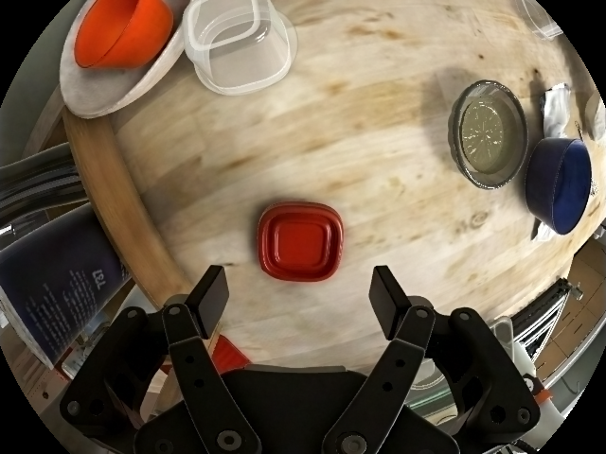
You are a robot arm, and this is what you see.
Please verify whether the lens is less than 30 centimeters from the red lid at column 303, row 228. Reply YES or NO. YES
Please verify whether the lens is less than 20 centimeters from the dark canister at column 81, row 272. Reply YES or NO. YES
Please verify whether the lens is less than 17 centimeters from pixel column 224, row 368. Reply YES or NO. NO
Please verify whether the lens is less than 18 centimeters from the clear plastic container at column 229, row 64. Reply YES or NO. YES
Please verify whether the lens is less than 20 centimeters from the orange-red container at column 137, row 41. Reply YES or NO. YES
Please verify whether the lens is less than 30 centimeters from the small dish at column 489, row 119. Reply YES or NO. YES
